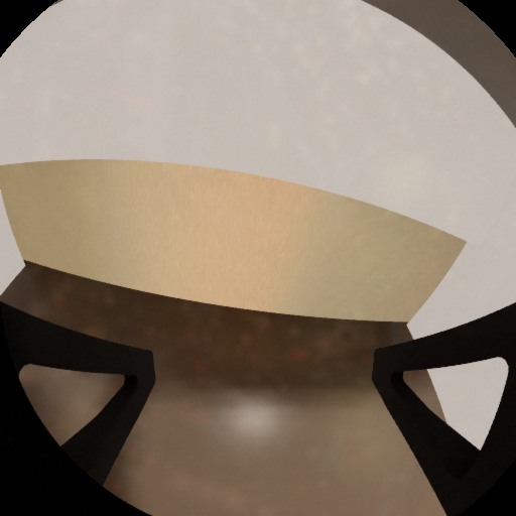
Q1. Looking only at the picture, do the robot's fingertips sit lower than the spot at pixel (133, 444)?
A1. No.

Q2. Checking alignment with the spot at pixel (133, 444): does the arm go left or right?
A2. From the hand's current position, the spot at pixel (133, 444) is to the left.

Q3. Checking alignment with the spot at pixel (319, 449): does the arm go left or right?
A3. From the hand's current position, the spot at pixel (319, 449) is to the right.

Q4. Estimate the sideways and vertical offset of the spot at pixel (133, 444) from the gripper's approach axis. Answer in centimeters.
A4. To line the gripper up with the spot at pixel (133, 444) in its own frame, it should move 23.1 centimeters left and 27.9 centimeters down.

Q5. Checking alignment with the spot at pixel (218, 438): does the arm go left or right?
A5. From the hand's current position, the spot at pixel (218, 438) is to the left.

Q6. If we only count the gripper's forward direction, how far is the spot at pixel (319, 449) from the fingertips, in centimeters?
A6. The forward offset of the spot at pixel (319, 449) from the gripper's fingertips along the gripper's axis is 28.2 centimeters.

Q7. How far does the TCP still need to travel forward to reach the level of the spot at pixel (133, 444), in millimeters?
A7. Along the gripper's pointing direction, the spot at pixel (133, 444) lies ahead of the fingertips by 217 millimeters.

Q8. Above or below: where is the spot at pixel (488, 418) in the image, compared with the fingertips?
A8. The spot at pixel (488, 418) appears below the fingertips in the image.

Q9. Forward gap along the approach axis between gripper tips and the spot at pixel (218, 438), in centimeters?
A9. The gripper's remaining advance to be level with the spot at pixel (218, 438) is 27.4 centimeters.

